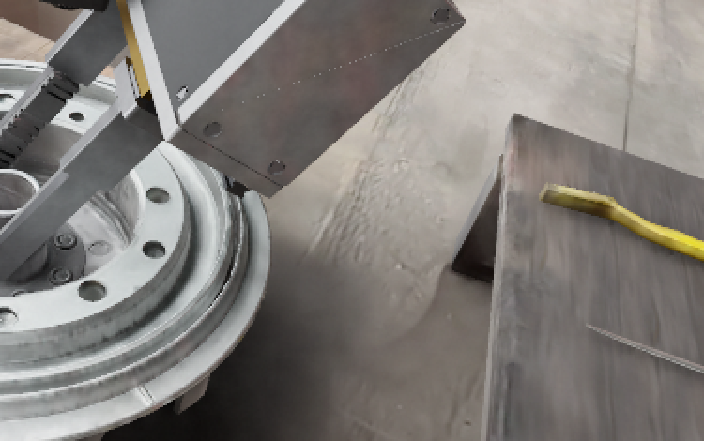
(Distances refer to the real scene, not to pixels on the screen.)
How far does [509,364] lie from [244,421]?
13.7cm

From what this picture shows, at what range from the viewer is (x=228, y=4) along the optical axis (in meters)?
0.236

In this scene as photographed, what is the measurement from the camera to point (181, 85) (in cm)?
23.6

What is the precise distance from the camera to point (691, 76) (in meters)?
0.906

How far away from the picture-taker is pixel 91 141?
11.05 inches

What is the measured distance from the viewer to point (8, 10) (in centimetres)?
65.0

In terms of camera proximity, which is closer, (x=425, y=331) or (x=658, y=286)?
(x=658, y=286)

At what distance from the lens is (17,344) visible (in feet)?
0.932

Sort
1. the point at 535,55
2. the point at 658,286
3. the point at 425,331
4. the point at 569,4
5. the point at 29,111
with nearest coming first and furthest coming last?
1. the point at 29,111
2. the point at 658,286
3. the point at 425,331
4. the point at 535,55
5. the point at 569,4

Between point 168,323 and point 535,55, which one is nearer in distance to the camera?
point 168,323

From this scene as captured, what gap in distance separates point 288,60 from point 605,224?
1.087 ft

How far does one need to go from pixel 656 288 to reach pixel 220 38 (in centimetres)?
32.9

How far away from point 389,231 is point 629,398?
216 mm

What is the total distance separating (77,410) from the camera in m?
0.279

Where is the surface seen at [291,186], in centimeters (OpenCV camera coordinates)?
(-4.1, -2.3, 59.7)

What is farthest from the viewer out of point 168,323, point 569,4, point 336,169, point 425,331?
point 569,4

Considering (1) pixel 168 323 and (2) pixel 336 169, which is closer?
(1) pixel 168 323

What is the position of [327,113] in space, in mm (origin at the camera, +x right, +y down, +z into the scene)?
(-7, -30, 244)

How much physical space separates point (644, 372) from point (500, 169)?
0.159m

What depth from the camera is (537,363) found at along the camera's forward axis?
416mm

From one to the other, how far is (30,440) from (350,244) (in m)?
0.324

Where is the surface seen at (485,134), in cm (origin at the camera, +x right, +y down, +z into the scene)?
(10.7, -7.0, 71.5)

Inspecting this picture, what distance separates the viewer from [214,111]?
0.230 metres
